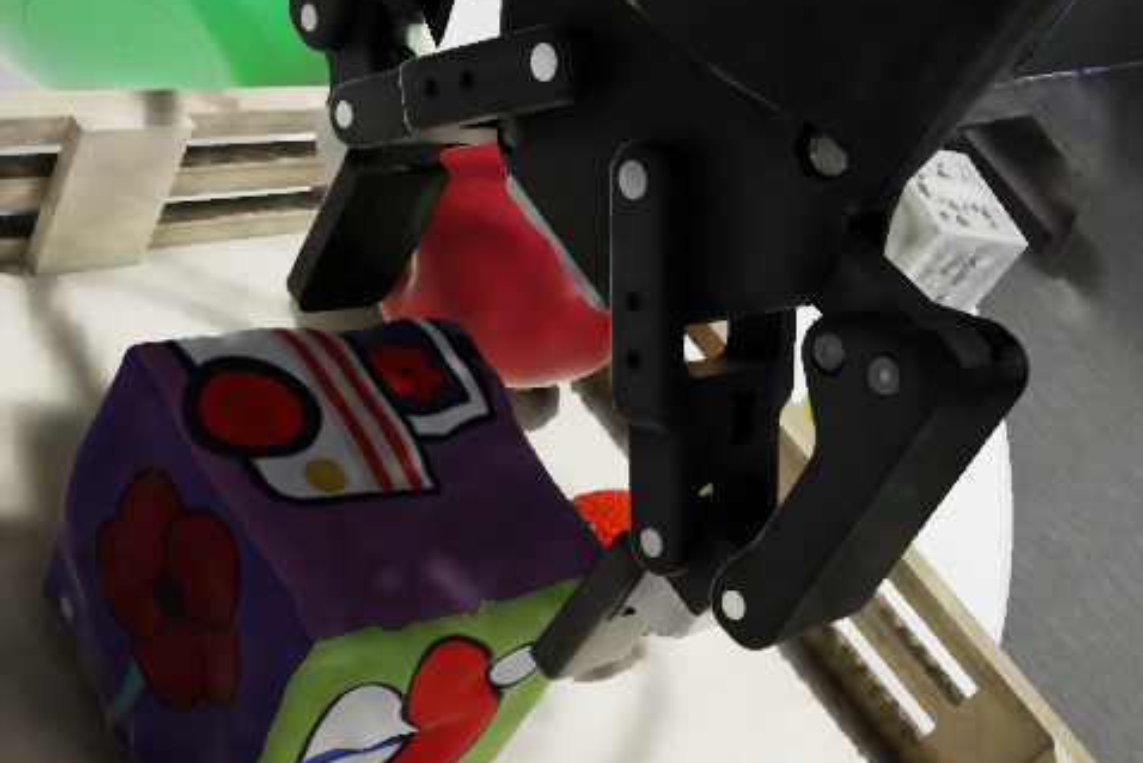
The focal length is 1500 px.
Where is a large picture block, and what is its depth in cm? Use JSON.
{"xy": [285, 560], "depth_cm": 26.4}
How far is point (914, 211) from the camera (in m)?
0.587
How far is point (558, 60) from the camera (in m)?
0.228
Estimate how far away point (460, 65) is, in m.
0.242
